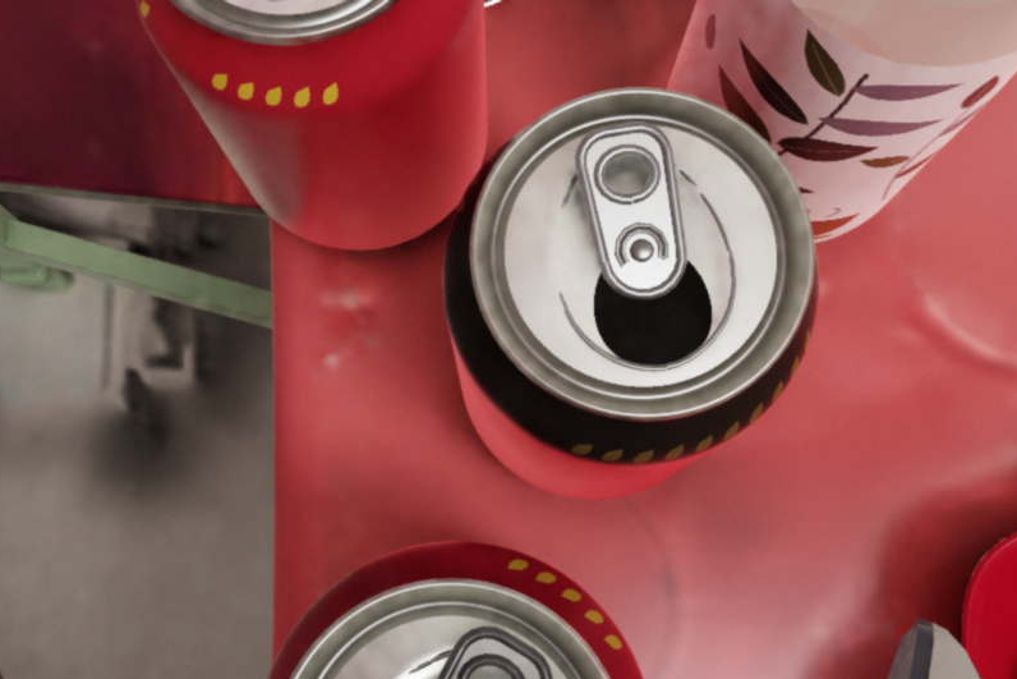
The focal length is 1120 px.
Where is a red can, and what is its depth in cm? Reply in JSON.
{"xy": [575, 375], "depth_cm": 18.4}
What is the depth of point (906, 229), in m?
0.30
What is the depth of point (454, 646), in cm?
17.2
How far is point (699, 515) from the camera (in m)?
0.29
